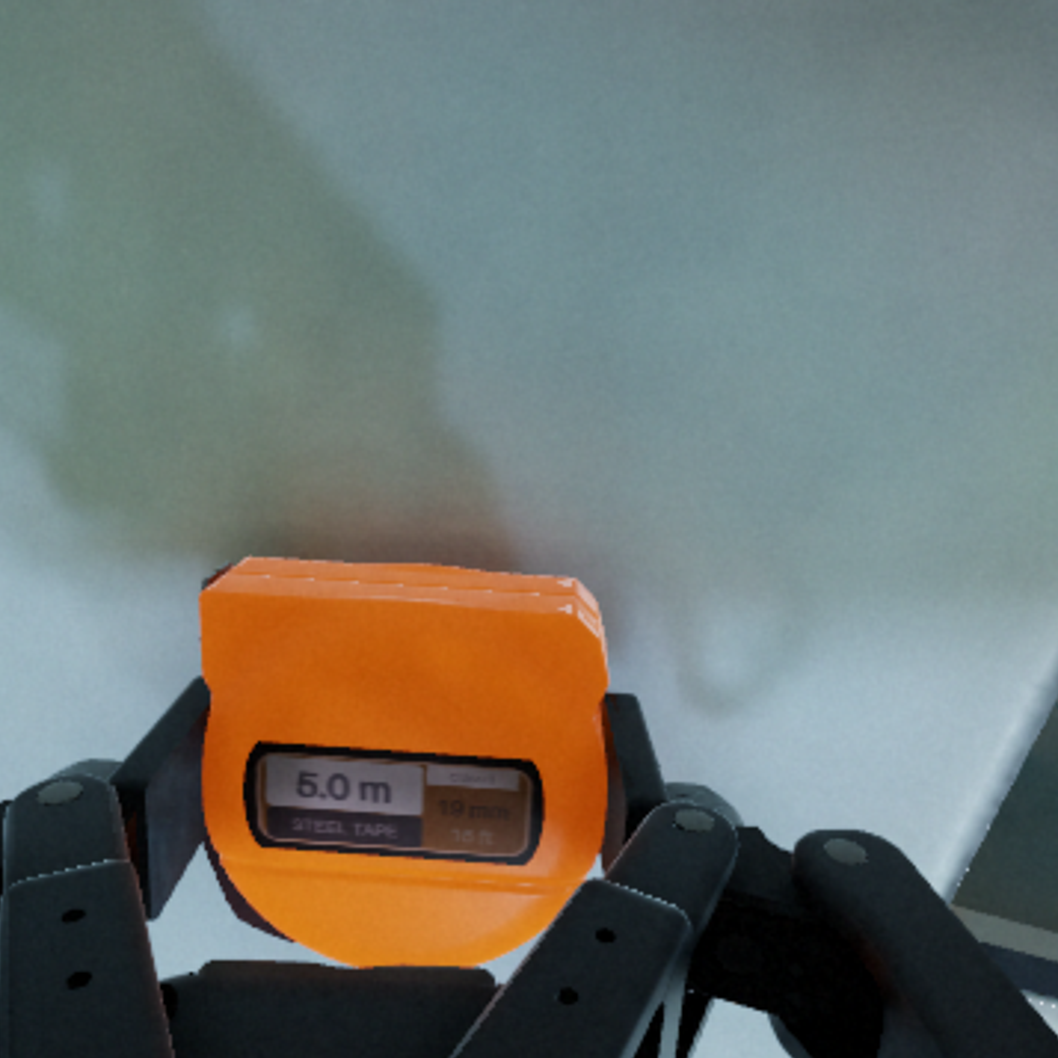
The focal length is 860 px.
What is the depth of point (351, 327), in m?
0.159
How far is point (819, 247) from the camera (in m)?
0.159
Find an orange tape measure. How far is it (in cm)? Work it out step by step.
Location: (463, 774)
Edge pixels: (202, 761), (604, 761)
Size in the image = 604 - 202 = 402 px
Actual size: about 6.3 cm
Distance = focal length * actual size / size in the image = 860 * 6.3 / 402 = 13.5 cm
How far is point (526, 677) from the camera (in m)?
0.131
